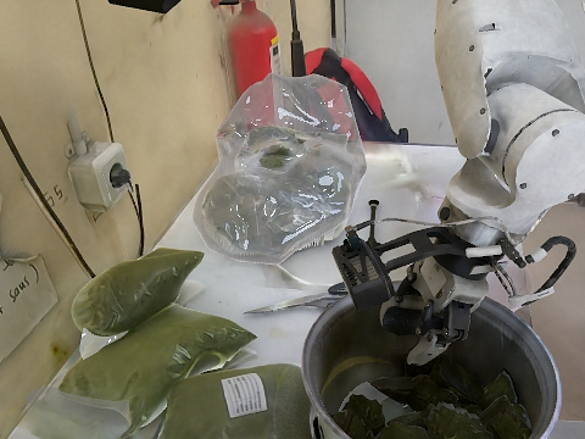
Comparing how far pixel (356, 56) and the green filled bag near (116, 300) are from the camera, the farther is pixel (356, 56).
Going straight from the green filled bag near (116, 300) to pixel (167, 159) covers 39.0 cm.
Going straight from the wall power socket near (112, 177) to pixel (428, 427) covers 52.9 cm.
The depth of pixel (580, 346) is 175.1 cm.
